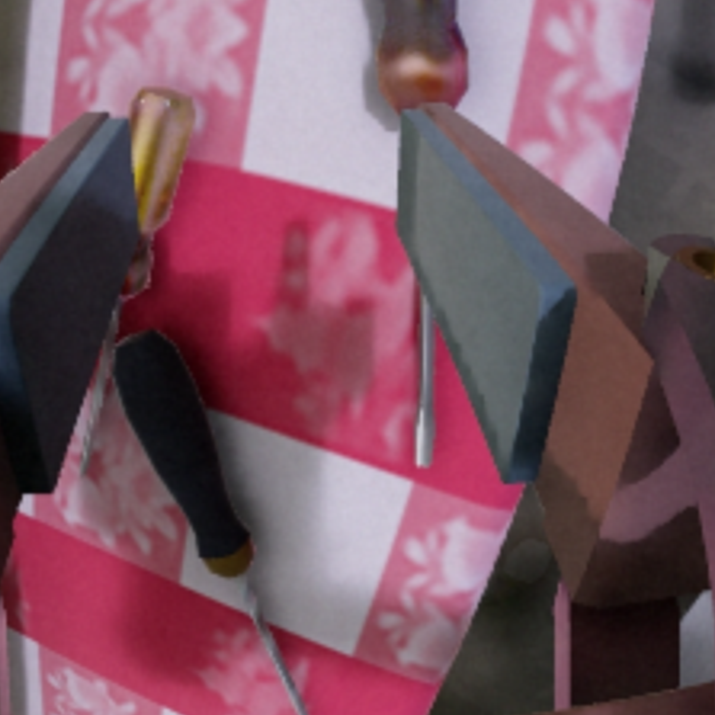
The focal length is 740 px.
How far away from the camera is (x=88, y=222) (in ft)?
0.245

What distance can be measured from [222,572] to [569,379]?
0.264 metres

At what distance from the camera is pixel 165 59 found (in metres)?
0.250

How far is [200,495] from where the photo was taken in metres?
0.284

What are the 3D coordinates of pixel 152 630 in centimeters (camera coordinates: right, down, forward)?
(-10.1, 14.1, 35.2)

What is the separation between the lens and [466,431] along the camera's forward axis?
26.8cm

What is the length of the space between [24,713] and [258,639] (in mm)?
223

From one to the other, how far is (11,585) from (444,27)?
362 millimetres

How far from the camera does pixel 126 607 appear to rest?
35.1cm

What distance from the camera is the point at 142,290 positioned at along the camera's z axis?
0.908 ft

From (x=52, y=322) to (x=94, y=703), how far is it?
413 millimetres

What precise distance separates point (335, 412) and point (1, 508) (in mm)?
227

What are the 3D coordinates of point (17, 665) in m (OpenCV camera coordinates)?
(-0.207, 0.197, 0.404)

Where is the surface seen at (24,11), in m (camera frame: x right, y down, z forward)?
(-0.132, -0.142, 0.257)

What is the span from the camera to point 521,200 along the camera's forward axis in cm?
6.8

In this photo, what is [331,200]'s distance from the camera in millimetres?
252

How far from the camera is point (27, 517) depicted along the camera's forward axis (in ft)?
1.152
